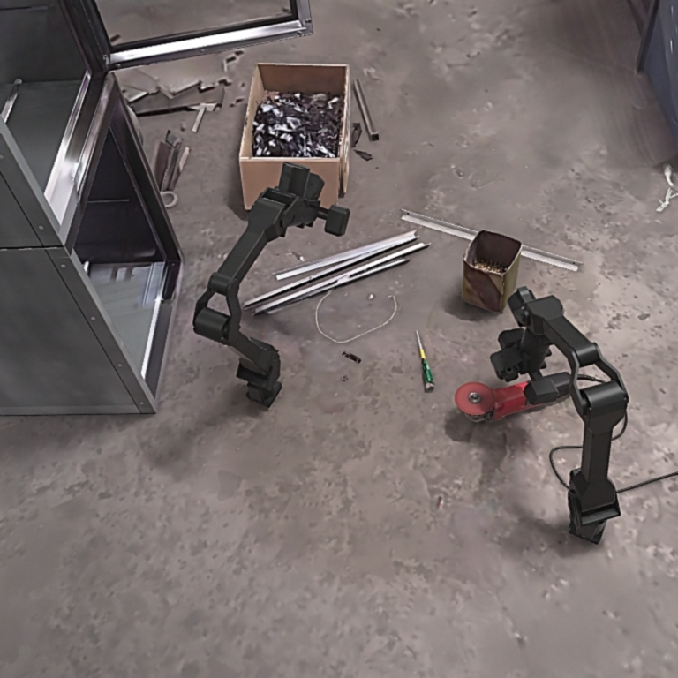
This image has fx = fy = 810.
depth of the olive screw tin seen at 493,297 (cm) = 193
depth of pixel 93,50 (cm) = 161
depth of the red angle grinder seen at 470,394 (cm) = 176
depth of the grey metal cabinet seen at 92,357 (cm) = 172
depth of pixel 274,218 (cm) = 159
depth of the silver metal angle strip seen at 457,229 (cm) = 214
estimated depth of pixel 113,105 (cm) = 167
